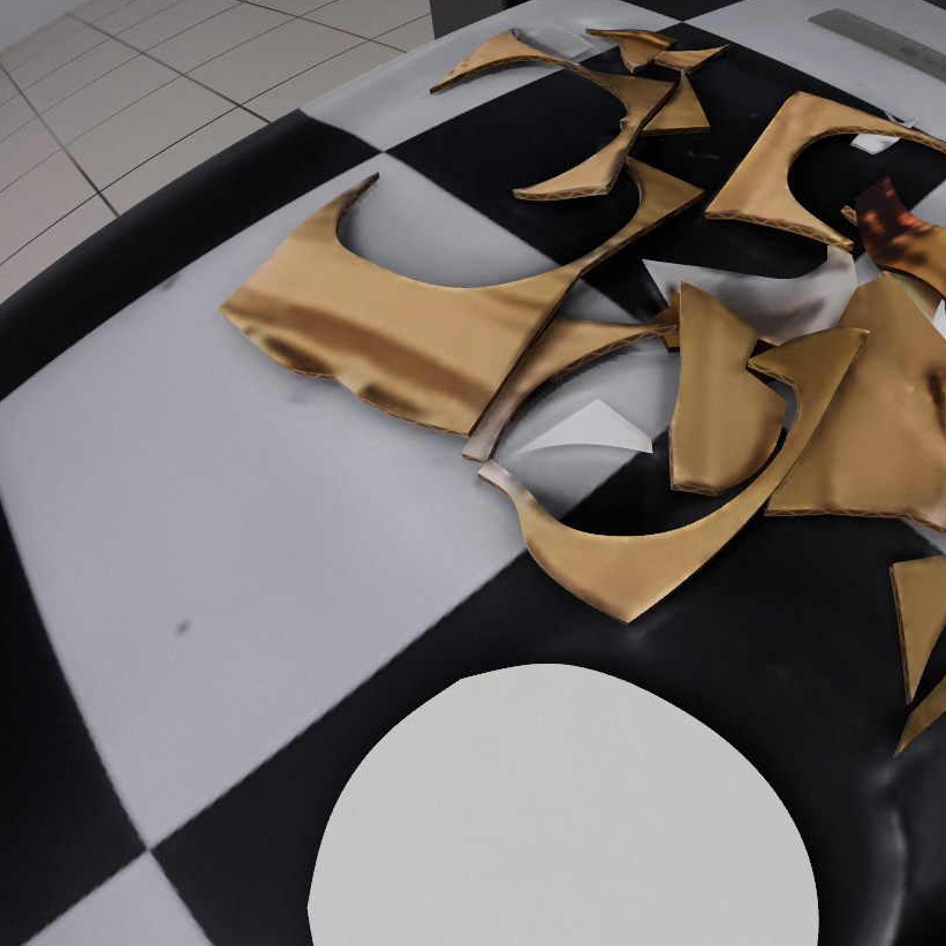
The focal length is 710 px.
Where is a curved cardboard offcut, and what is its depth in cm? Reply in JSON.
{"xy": [637, 99], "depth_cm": 20.6}
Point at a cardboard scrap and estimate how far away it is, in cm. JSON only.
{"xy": [739, 434], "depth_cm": 13.4}
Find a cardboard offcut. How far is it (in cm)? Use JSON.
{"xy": [322, 332], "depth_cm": 14.9}
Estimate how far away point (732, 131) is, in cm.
20.2
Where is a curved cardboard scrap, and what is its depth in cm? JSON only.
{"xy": [618, 582], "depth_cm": 11.7}
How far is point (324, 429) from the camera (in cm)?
14.1
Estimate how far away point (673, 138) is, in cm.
19.9
